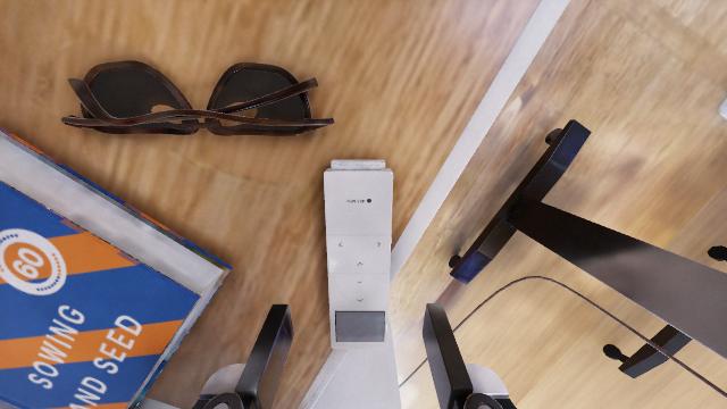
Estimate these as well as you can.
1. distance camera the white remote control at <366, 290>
16.5 centimetres
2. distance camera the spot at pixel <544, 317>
107.3 centimetres
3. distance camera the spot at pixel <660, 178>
90.5 centimetres
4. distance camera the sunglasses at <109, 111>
14.6 centimetres
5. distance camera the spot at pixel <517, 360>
114.0 centimetres
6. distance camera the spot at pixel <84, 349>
14.7 centimetres
